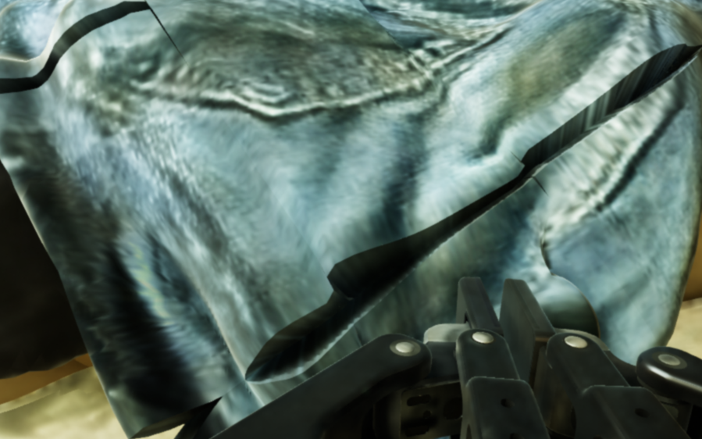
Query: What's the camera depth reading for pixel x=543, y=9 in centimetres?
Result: 23.1 centimetres
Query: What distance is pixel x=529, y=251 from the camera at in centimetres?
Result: 17.2 centimetres
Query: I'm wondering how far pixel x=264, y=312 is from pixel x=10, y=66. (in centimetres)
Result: 13.7 centimetres
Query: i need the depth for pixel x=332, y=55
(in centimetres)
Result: 21.5 centimetres
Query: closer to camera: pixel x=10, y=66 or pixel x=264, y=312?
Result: pixel x=264, y=312
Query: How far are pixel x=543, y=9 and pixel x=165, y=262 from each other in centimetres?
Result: 19.5 centimetres
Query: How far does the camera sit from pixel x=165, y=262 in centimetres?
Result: 20.4 centimetres
